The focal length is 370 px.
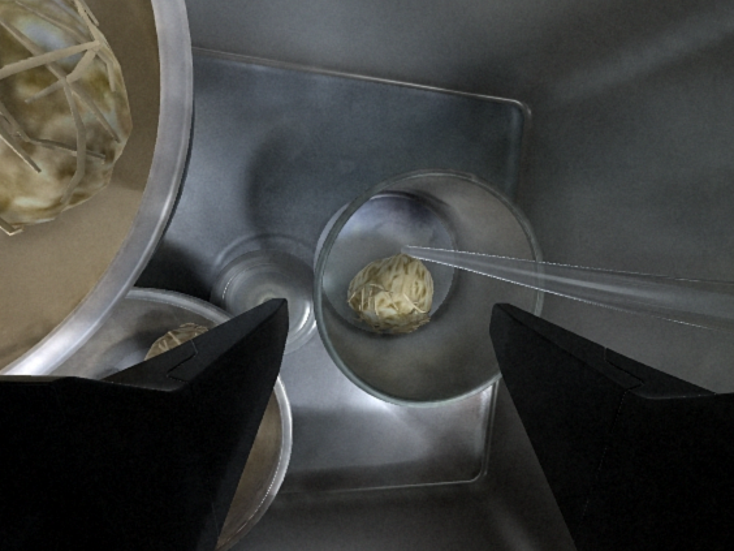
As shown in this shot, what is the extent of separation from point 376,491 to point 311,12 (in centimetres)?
45.8

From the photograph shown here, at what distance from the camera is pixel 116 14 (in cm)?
15.4

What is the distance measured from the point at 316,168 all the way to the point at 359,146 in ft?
0.156

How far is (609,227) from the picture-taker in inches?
11.32

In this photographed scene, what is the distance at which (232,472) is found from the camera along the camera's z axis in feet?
0.260

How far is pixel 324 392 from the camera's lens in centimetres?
39.8

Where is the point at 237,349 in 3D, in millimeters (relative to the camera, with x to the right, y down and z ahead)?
(-26, 15, 77)

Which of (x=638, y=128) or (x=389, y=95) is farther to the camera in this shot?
(x=389, y=95)

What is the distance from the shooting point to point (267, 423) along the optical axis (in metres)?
0.356

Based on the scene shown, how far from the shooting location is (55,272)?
0.548ft

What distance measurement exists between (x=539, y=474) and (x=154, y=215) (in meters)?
0.390

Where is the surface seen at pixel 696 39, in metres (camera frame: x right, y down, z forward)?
(0.206, -0.148, 0.226)

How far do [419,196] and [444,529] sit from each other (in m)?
0.336

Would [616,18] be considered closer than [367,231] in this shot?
Yes

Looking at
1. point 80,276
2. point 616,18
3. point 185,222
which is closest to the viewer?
point 80,276

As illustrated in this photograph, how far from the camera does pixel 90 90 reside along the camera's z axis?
110mm

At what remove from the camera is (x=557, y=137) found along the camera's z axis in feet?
1.144

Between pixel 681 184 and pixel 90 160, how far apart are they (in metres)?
0.311

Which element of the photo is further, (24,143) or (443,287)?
(443,287)

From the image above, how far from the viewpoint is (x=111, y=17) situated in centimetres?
15.6

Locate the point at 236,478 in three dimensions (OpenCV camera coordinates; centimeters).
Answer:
(-2.8, 4.3, 8.1)

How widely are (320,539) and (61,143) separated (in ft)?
1.261

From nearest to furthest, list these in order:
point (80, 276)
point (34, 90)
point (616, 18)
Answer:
point (34, 90), point (80, 276), point (616, 18)
